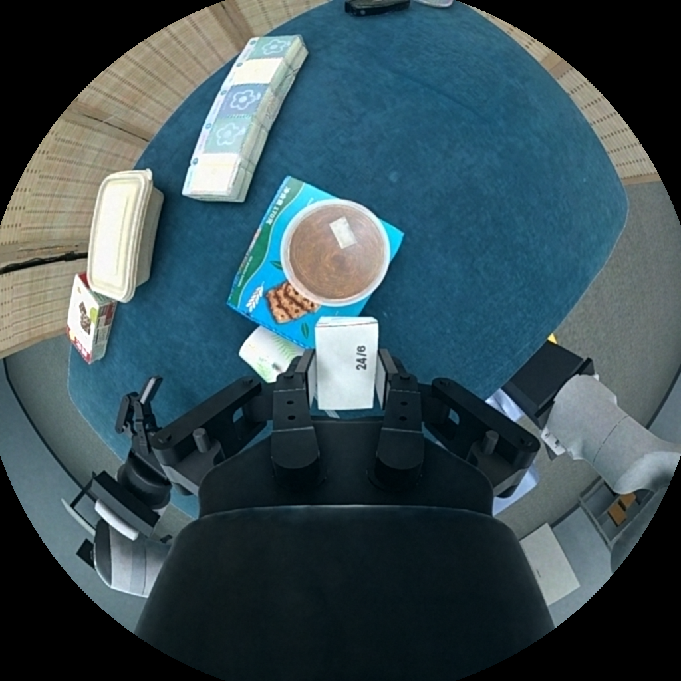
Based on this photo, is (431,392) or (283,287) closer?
(431,392)

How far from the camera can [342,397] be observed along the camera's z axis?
0.156 m

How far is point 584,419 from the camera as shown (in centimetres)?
25.9

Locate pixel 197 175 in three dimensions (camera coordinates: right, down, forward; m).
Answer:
(-0.165, -0.191, 0.209)

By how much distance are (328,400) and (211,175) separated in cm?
27.0

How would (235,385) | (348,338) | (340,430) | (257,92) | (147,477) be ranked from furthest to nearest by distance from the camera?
1. (147,477)
2. (257,92)
3. (348,338)
4. (235,385)
5. (340,430)

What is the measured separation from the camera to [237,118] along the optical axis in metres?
0.185

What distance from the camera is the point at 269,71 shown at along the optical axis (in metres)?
0.162

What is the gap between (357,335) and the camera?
144 millimetres

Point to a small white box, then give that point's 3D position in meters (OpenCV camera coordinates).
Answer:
[356, 339], at (0.010, -0.001, 0.145)

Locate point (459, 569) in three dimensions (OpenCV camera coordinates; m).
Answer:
(0.013, 0.024, 0.016)

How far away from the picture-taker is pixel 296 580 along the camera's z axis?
15mm

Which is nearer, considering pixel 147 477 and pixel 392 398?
pixel 392 398

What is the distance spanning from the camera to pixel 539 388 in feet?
1.231

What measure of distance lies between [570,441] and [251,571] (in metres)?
0.518

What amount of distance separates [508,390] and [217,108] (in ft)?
2.612

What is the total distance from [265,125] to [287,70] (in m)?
0.096

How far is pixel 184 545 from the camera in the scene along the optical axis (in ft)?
0.070
